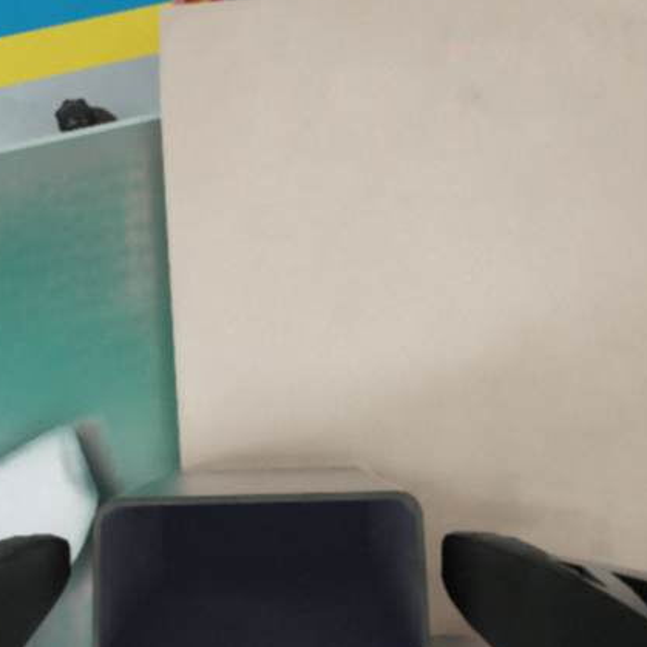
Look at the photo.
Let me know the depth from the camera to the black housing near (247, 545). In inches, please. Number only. 4.9
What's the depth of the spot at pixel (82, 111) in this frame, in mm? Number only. 819
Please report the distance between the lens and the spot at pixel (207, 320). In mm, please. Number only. 137
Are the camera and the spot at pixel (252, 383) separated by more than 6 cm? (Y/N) Y.
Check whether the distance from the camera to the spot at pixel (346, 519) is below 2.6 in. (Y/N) N.
